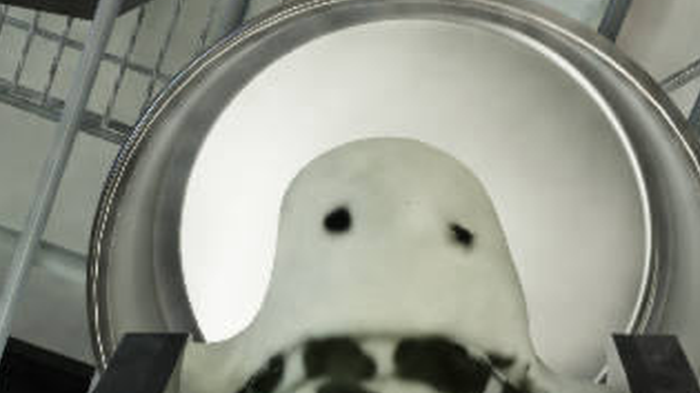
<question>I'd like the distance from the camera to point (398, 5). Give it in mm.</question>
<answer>around 216 millimetres</answer>
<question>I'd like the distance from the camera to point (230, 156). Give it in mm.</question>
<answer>around 226 millimetres</answer>
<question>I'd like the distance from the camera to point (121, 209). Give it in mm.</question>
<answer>around 204 millimetres</answer>
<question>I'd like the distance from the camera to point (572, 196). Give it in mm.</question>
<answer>around 225 millimetres</answer>
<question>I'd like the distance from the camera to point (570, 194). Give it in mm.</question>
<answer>around 225 millimetres</answer>
